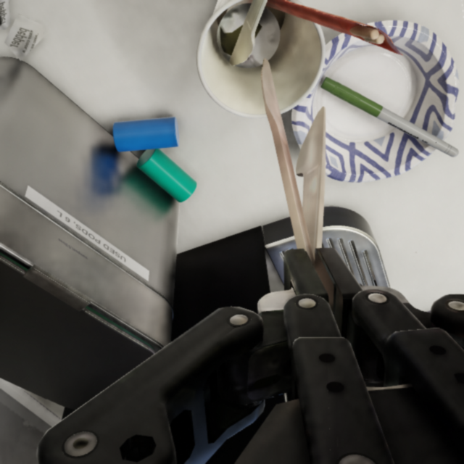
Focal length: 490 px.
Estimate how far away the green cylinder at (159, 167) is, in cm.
49.8
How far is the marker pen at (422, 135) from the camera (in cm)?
47.3
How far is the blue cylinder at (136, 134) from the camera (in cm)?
48.2
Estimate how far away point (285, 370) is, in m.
0.120
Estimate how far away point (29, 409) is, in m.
0.626
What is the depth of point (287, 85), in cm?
37.9
